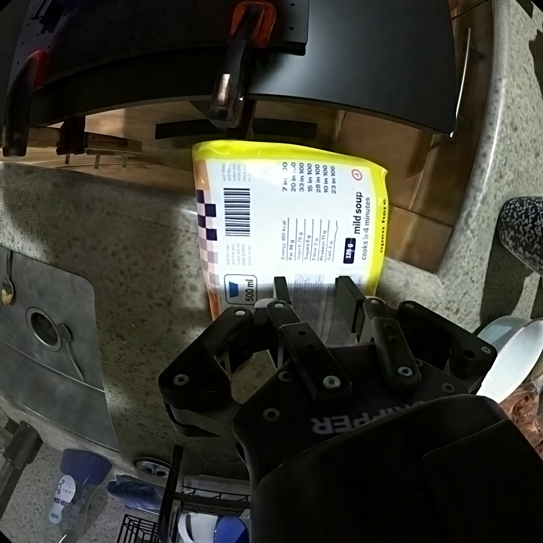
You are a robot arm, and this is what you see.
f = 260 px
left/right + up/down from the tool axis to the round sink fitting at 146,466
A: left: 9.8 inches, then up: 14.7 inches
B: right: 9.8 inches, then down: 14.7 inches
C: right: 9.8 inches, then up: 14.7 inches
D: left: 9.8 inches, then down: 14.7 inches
D
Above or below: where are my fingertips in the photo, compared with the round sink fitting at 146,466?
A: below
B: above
B
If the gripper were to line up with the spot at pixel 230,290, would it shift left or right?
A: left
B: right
A
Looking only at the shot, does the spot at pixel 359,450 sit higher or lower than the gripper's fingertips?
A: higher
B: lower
B
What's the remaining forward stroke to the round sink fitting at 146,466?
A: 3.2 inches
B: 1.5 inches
B
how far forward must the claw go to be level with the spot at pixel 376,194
0.3 inches
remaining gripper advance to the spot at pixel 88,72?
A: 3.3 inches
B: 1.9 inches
B
